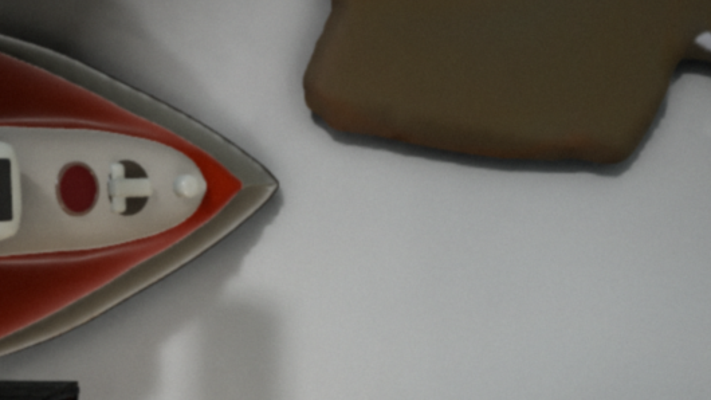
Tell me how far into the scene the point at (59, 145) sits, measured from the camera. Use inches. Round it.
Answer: 10 in, roughly.
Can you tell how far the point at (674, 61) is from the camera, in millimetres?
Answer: Somewhere near 351 mm.
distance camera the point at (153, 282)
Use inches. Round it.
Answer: 13 in from the camera.
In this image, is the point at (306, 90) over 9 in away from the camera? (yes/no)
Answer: yes
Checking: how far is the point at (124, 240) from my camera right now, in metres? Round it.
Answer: 0.28 m.
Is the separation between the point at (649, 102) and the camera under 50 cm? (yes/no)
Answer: yes
